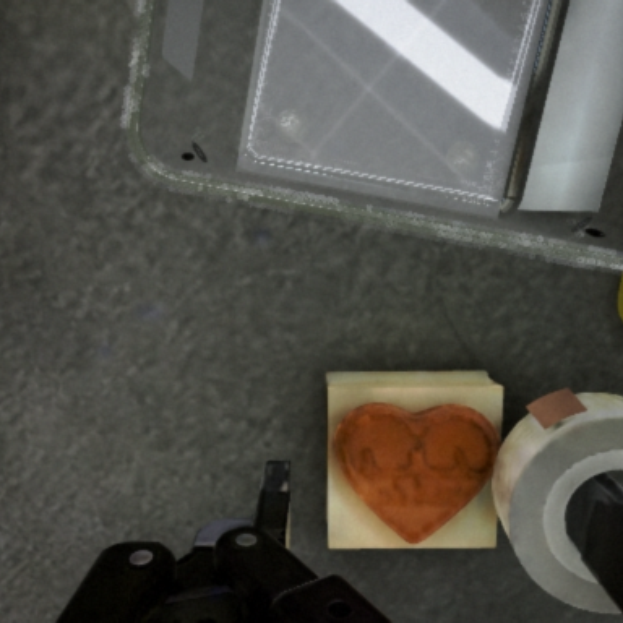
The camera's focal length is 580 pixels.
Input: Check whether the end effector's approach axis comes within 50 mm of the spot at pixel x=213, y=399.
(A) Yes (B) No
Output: (B) No
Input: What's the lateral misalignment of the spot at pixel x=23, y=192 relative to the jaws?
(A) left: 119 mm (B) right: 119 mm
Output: (A) left: 119 mm
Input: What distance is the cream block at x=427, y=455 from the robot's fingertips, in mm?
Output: 8 mm
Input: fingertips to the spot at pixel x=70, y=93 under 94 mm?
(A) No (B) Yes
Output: (A) No
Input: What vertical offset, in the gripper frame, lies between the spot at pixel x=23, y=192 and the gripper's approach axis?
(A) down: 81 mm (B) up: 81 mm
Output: (B) up: 81 mm
